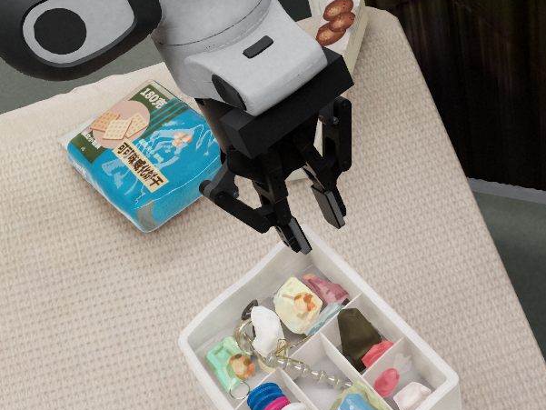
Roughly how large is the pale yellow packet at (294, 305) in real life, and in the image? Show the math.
Actual span: about 3.6 cm
Opposite edges: (281, 320), (309, 290)
Apparent span = sqrt((309 - 281)^2 + (320 - 290)^2) = 41 px
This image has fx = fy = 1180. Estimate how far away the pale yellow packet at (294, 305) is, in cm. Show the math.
Depth = focal length * actual span / apparent span = 1180 * 3.6 / 41 = 103.6 cm
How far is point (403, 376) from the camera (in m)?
1.001
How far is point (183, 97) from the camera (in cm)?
148.1
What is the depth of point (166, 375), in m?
1.258
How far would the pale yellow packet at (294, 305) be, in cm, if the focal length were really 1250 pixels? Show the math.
Depth = focal length * actual span / apparent span = 1250 * 3.6 / 41 = 109.8 cm
